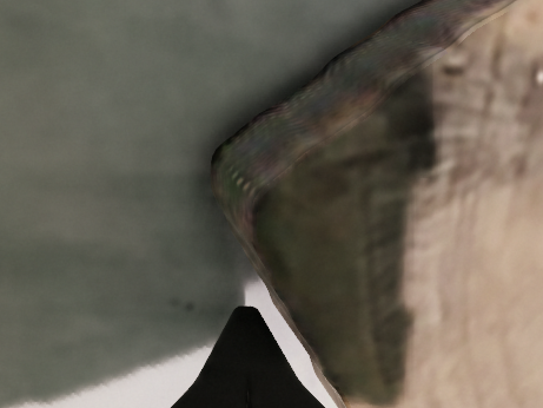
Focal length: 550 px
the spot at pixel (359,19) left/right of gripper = Right
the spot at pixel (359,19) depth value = 11.1 cm
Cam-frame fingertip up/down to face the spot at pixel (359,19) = Up
